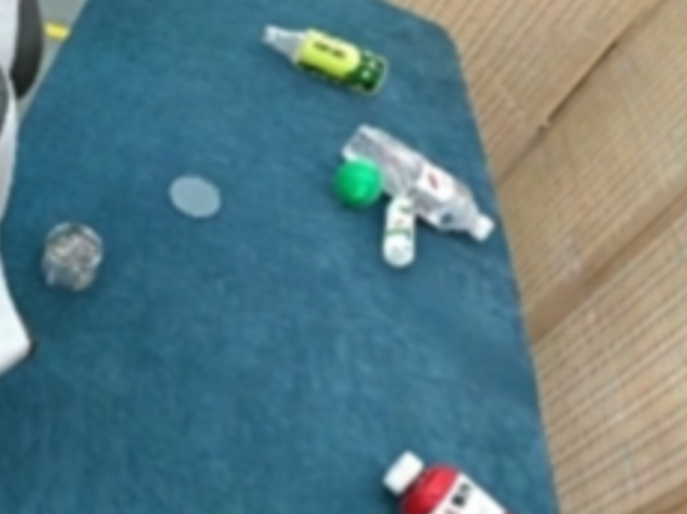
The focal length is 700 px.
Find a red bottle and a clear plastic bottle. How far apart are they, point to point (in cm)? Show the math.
Red bottle: at (441, 506), depth ≈ 66.1 cm
Clear plastic bottle: at (426, 182), depth ≈ 94.3 cm
Offset across the image ≈ 37.8 cm
Depth offset = 94.3 - 66.1 = 28.2 cm
Distance = √(offset across the image² + depth offset²) = √(37.8² + 28.2²) = 47.2 cm
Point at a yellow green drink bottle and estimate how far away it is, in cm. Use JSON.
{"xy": [337, 66], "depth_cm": 104.2}
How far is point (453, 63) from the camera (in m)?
1.33
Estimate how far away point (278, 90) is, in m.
1.00
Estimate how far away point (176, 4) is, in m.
1.02
